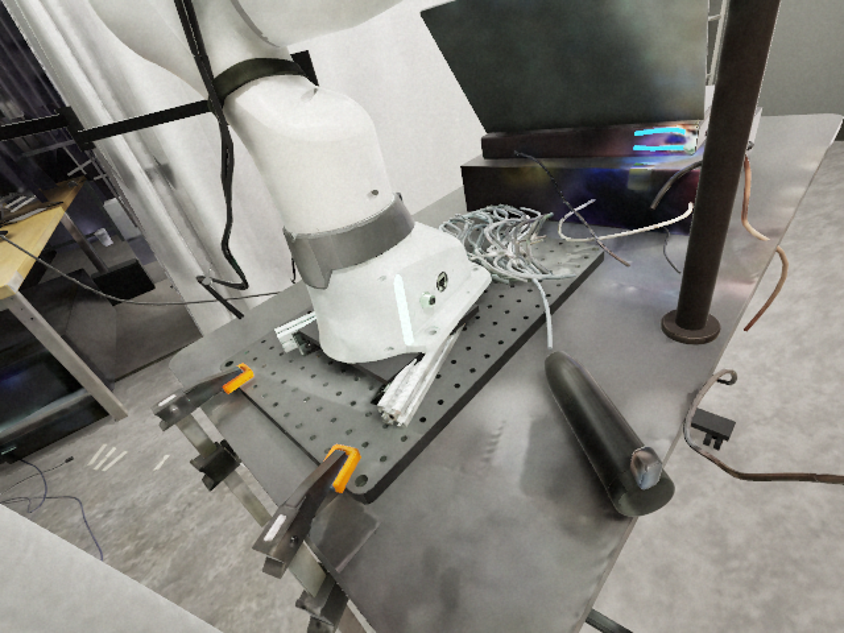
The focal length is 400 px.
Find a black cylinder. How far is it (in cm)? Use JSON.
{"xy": [636, 466], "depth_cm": 25.5}
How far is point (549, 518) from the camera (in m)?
0.290
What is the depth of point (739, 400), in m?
1.372
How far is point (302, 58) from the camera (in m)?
0.649
